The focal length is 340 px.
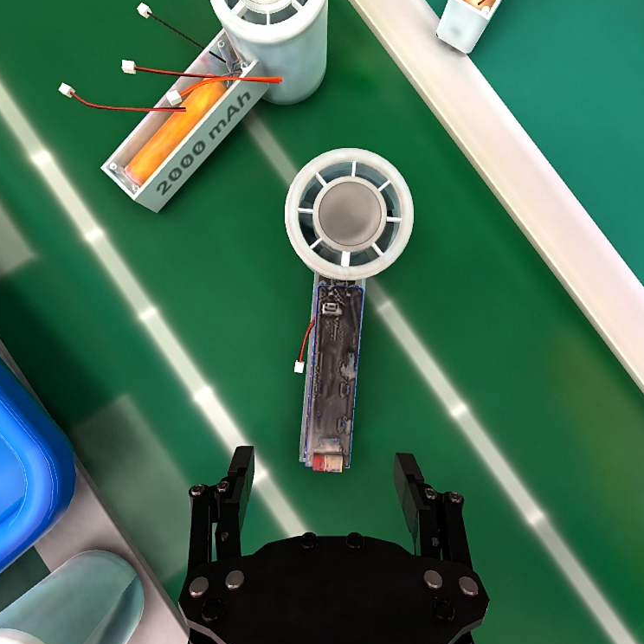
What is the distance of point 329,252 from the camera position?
16.6 centimetres

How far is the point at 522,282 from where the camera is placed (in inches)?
8.75

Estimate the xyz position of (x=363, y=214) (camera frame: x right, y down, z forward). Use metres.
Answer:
(0.019, -0.048, 0.154)

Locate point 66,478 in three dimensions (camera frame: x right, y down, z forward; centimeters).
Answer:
(-11.5, 7.0, 15.4)

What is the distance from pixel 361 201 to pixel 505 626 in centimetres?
25.5

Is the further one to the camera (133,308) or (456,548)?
(133,308)

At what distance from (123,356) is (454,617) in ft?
0.65

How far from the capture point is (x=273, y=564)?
4.26 inches

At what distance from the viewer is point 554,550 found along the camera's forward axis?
209 mm

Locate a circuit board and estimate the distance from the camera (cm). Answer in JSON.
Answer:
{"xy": [335, 369], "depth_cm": 17.2}

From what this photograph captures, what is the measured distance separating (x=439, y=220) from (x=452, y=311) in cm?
5.9

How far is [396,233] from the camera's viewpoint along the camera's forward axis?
0.16m

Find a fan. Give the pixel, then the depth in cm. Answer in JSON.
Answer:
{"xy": [268, 42], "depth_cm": 16.6}

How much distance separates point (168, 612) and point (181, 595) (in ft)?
0.42

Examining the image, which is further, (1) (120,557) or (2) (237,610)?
(1) (120,557)

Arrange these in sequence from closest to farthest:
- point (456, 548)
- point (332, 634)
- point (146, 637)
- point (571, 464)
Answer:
point (332, 634) → point (456, 548) → point (146, 637) → point (571, 464)

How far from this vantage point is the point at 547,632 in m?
0.20

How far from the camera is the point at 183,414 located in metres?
0.20

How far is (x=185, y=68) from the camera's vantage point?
0.22 meters
